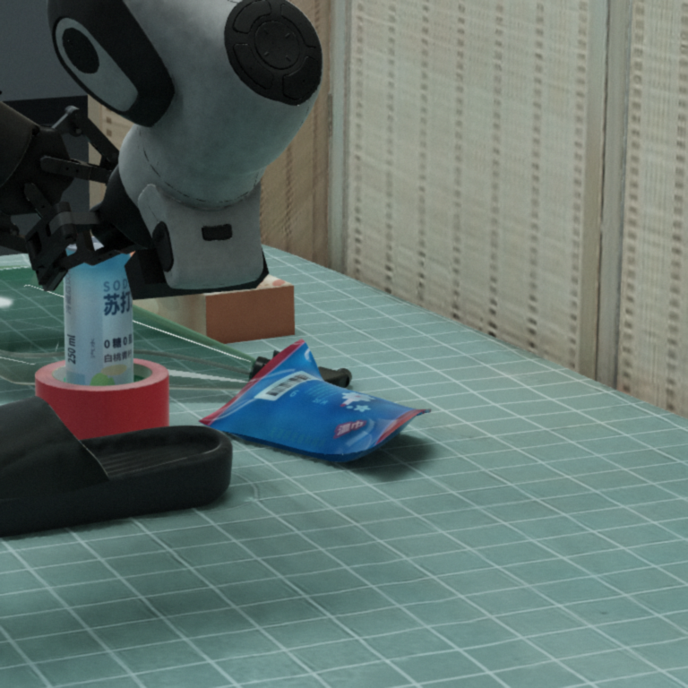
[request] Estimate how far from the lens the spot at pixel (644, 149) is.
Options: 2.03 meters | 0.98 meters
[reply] 2.03 meters
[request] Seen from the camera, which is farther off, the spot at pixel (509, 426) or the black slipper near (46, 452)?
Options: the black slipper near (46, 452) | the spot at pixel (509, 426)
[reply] the spot at pixel (509, 426)
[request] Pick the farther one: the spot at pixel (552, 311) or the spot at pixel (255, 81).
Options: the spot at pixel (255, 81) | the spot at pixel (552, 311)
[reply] the spot at pixel (552, 311)
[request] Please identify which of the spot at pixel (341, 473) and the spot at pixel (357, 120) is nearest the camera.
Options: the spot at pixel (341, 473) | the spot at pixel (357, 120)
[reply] the spot at pixel (341, 473)
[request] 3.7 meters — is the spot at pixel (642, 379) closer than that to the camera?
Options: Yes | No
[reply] Yes
